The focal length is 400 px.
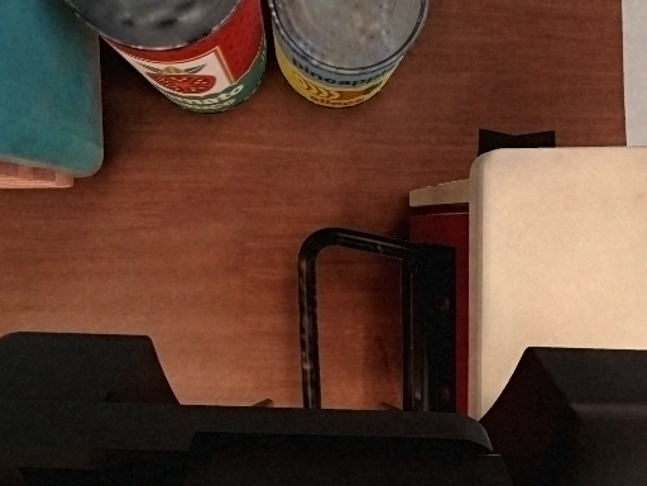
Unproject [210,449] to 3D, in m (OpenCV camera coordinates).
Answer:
(-0.011, 0.019, 0.038)

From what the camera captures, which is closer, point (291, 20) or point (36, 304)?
point (291, 20)

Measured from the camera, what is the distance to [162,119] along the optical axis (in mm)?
206

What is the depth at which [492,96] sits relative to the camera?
21.7 cm

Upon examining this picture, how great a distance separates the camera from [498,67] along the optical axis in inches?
8.50

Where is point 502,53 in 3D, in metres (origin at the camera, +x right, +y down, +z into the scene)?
(0.097, -0.102, 0.216)

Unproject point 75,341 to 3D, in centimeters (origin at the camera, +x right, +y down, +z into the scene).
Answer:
(-3.0, 1.2, 5.0)

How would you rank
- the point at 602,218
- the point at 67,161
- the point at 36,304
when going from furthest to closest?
the point at 36,304 → the point at 67,161 → the point at 602,218

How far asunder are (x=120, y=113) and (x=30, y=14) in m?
0.08

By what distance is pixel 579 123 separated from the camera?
22.1 cm

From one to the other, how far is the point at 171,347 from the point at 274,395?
0.06m

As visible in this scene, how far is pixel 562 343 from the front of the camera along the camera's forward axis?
12.1 cm

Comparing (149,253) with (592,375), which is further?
(149,253)

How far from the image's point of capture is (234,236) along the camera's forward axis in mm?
213

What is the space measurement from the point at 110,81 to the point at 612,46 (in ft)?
0.88

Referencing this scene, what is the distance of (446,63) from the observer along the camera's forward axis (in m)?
0.21

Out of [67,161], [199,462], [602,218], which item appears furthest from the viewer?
[67,161]

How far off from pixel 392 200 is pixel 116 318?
0.517ft

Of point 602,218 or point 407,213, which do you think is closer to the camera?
point 602,218

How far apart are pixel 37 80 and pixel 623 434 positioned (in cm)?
16.8

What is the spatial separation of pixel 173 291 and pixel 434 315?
0.434ft

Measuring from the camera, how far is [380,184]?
21.6cm

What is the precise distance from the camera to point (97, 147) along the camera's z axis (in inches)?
6.85
